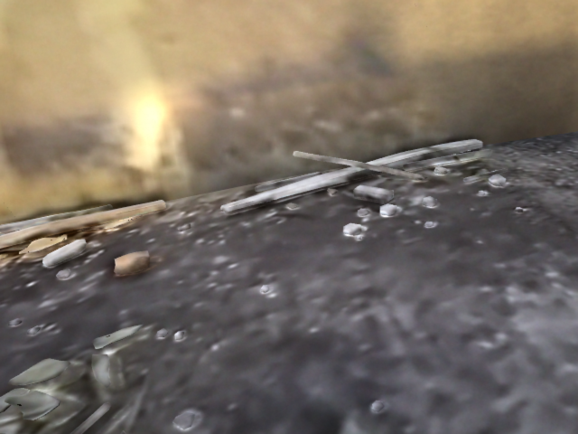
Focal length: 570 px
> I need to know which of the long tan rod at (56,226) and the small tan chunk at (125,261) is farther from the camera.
The long tan rod
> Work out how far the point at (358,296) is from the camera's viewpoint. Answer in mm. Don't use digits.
Two hundred ninety-nine millimetres
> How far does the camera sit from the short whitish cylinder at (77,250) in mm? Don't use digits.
Three hundred eighty-five millimetres
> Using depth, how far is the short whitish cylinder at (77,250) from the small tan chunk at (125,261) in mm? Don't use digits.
Fifty-six millimetres
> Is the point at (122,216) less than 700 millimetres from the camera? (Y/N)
Y
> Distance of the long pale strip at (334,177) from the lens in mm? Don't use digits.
Four hundred thirty-nine millimetres
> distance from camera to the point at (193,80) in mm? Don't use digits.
Four hundred thirty-five millimetres
